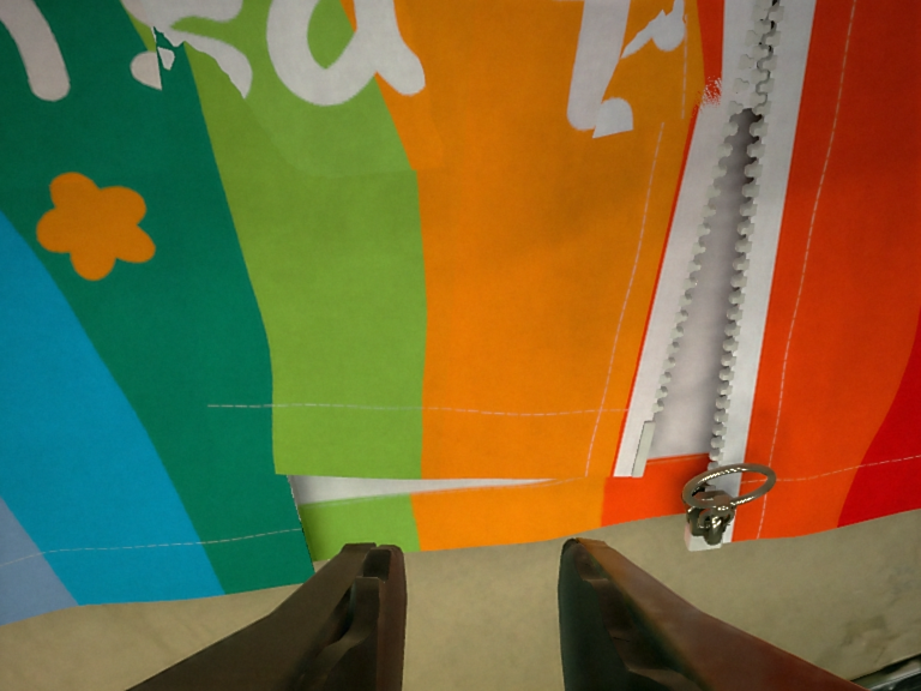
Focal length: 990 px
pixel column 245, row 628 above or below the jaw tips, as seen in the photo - below
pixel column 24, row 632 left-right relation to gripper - left
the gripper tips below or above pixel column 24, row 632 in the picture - above
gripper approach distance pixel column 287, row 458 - 5.7 centimetres
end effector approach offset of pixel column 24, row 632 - 6.4 centimetres
